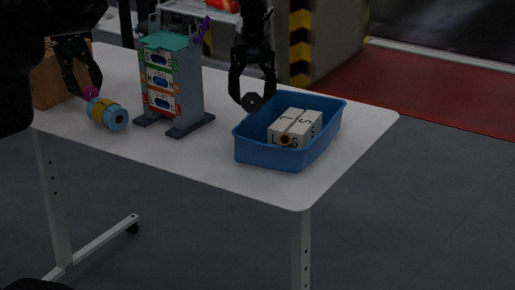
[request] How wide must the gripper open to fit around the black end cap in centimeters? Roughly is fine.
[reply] 5
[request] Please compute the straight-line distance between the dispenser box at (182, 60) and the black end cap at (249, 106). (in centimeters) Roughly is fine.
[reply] 35
